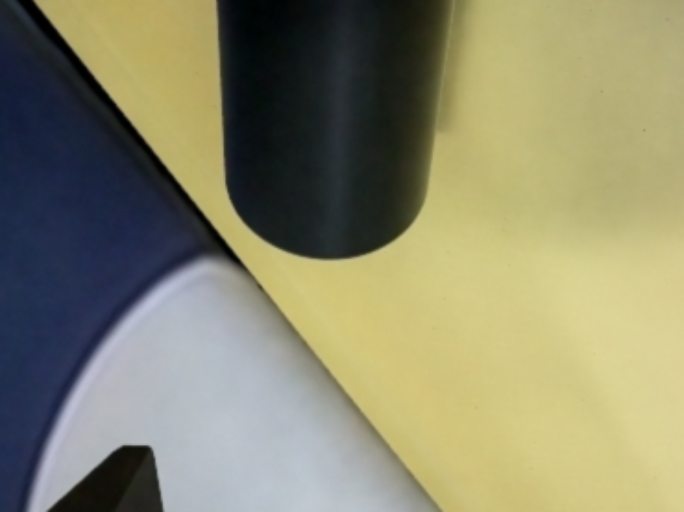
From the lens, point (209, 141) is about 10 inches away.
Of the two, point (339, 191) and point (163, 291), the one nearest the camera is point (339, 191).
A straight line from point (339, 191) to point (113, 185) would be 3 inches long.
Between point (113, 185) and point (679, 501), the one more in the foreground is point (113, 185).
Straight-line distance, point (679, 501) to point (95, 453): 6 inches.
